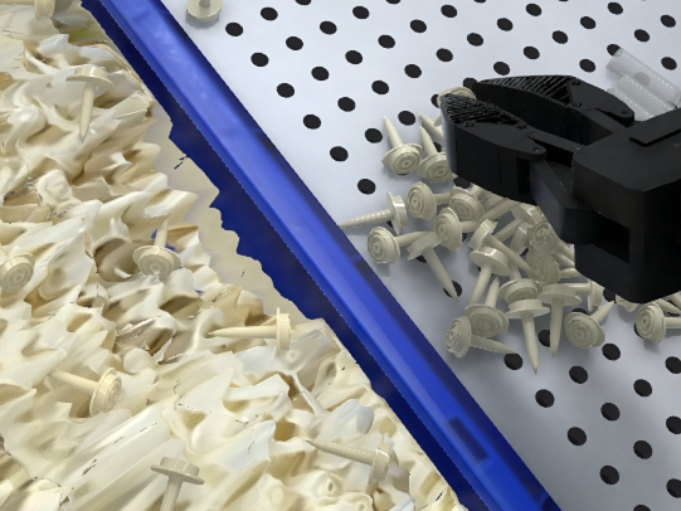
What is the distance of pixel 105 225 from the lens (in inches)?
26.63

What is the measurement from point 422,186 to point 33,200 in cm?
20.0

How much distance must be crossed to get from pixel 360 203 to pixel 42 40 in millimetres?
184

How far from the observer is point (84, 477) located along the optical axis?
608 mm

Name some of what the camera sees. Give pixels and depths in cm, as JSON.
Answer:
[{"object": "cream plastic spike", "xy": [648, 317], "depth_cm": 71.8}, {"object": "blue crate", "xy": [273, 224], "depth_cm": 65.6}]

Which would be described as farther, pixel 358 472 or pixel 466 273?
pixel 466 273

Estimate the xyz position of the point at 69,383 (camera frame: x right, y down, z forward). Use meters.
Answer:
(-0.120, 0.057, 0.614)

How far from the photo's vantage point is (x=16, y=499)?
1.986 ft

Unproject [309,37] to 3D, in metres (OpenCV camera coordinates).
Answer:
(-0.018, -0.124, 0.783)

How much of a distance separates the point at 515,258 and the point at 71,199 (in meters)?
0.229

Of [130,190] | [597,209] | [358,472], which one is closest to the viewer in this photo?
[597,209]

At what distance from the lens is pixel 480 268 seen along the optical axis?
0.736 m

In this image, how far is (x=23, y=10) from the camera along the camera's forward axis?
2.307 feet

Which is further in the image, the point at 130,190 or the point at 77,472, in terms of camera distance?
the point at 130,190

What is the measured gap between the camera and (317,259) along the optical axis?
2.108 ft

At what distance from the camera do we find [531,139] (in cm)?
62.2

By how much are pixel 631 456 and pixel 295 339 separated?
0.182 metres

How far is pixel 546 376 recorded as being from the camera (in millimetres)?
699
